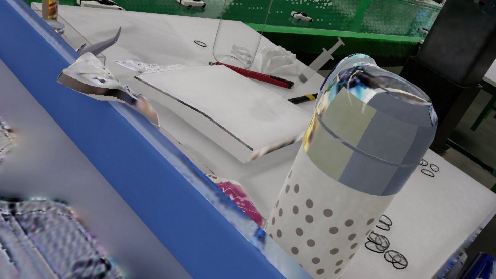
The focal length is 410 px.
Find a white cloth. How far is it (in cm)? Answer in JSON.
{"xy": [284, 62], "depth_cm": 67.2}
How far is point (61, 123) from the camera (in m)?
0.32
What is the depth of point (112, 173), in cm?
28.6
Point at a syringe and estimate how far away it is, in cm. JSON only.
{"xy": [316, 63], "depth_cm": 47.9}
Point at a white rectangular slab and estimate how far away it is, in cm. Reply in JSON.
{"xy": [205, 99], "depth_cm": 42.5}
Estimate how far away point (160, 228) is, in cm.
26.3
